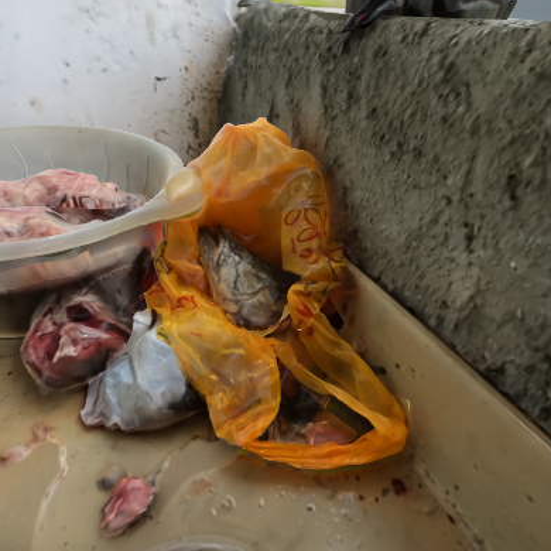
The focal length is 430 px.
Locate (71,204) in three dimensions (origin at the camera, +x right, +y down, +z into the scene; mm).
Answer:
(-177, -62, 383)

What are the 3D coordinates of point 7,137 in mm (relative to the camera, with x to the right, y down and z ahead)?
(-263, -136, 438)

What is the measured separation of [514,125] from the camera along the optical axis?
209 mm

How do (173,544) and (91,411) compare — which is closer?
(173,544)

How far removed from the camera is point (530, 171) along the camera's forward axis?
20.7cm

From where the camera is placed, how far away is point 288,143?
395mm

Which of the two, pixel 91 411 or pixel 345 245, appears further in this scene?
pixel 345 245

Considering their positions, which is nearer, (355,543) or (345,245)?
(355,543)

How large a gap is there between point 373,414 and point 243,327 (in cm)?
11.5

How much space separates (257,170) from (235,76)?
0.236 meters

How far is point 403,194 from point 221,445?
0.685 ft

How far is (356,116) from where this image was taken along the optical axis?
0.327 m

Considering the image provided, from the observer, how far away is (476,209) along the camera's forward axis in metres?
0.242

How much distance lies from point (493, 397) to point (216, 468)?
0.562 feet

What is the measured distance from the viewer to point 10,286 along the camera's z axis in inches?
11.98

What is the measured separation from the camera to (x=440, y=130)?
25.3 cm

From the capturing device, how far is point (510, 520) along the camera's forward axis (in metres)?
0.224

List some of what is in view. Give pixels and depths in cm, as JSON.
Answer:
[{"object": "orange plastic bag", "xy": [283, 235], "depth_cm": 34.1}, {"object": "whitish crumpled scrap", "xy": [151, 390], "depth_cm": 28.2}]
